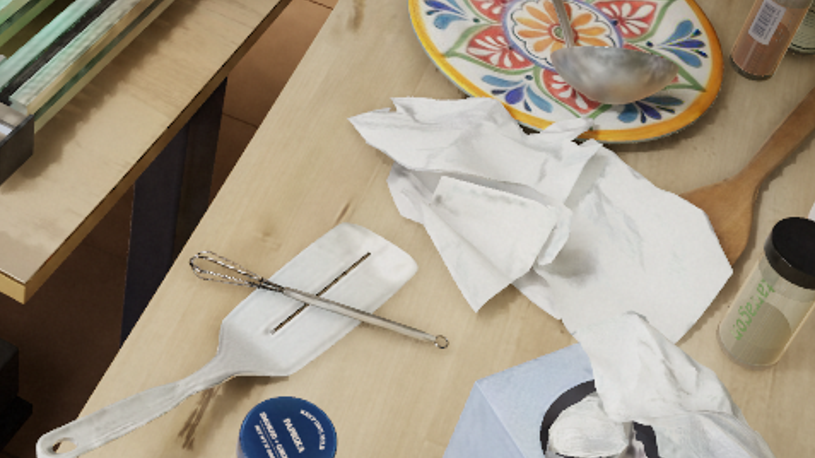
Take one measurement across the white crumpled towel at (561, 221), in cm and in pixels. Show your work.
Real size ≈ 24.1 cm
Edge pixels: (389, 187), (724, 254)
Size in the image = √((724 - 389)² + (254 - 187)²) = 342 px
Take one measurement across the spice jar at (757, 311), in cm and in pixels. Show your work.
Real size ≈ 4.5 cm
Edge pixels: (734, 298), (796, 335)
Size in the image = √((796 - 734)² + (335 - 298)²) = 72 px
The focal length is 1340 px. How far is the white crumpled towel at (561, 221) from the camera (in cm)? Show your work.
Depth = focal length × real size / size in the image = 1340 × 24.1 / 342 = 94.4 cm
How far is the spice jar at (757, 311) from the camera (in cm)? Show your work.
Depth = focal length × real size / size in the image = 1340 × 4.5 / 72 = 83.8 cm
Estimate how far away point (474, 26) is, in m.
1.098
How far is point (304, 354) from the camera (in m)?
0.841
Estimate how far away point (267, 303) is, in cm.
86.4
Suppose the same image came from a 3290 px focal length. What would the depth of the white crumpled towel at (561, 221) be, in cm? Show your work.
Depth = focal length × real size / size in the image = 3290 × 24.1 / 342 = 231.8 cm
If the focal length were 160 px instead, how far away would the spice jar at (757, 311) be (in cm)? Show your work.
Depth = focal length × real size / size in the image = 160 × 4.5 / 72 = 10.0 cm
